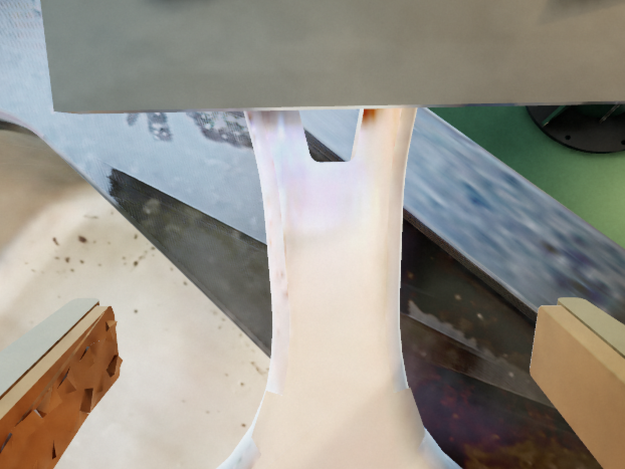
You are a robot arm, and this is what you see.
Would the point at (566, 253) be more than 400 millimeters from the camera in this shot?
No.
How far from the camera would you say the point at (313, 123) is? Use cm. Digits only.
19.4
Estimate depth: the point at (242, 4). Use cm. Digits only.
1.7
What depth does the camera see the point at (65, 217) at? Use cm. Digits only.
39.2
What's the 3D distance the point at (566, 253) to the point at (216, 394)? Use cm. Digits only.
28.4
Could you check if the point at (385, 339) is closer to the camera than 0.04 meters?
No.
